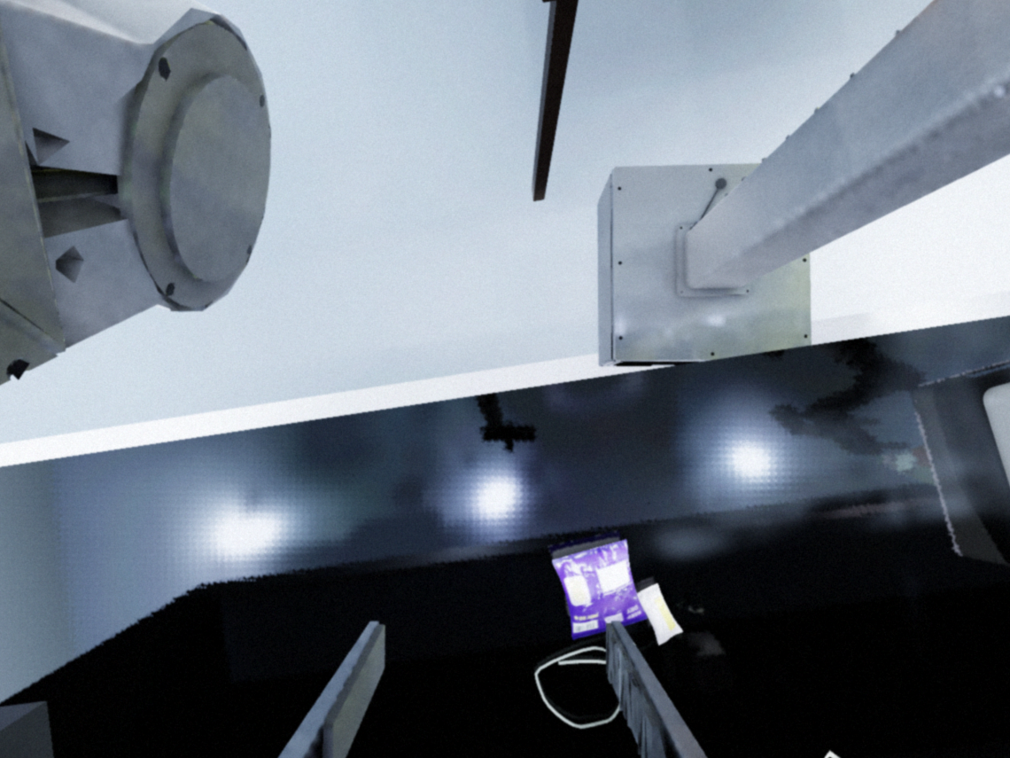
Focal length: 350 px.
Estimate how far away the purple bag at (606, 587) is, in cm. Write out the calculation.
True size ≈ 10.9 cm
Opposite edges: (566, 598), (633, 580)
Apparent size = √((633 - 566)² + (598 - 580)²) = 69 px
Distance from the camera = focal length · true size / apparent size = 350 · 10.9 / 69 = 55.3 cm
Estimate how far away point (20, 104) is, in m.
0.049
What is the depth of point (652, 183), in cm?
92.7
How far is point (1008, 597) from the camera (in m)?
0.550
